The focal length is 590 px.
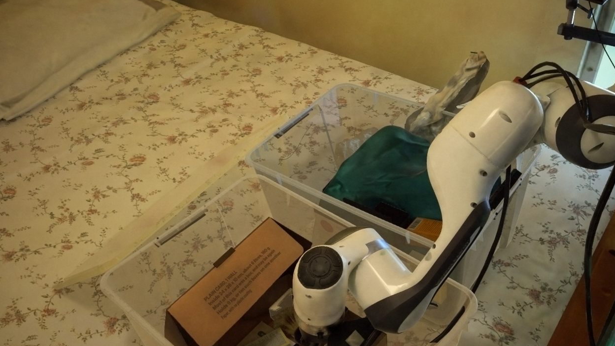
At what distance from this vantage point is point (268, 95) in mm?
1896

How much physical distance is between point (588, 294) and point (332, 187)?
0.54m

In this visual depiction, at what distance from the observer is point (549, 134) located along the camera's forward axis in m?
0.85

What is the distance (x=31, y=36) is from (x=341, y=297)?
4.941 feet

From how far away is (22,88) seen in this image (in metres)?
1.84

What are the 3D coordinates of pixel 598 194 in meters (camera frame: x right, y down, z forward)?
(0.728, 0.054, 1.468)

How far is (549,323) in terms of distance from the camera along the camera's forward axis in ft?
3.98

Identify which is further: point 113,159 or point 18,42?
point 18,42

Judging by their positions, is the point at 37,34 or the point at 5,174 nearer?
the point at 5,174

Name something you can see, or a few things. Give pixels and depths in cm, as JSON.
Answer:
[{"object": "grey plastic bag", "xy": [472, 68], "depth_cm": 131.0}, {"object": "clear crate lid", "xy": [135, 232], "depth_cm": 120.2}]

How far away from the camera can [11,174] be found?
163.8 cm

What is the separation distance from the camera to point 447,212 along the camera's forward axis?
866mm

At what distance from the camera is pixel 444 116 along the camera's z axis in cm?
135.7

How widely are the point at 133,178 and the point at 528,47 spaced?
4.196ft

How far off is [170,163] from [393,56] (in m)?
1.03

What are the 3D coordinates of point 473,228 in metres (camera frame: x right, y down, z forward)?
(0.242, 0.082, 0.858)

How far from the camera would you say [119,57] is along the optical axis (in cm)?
210.6
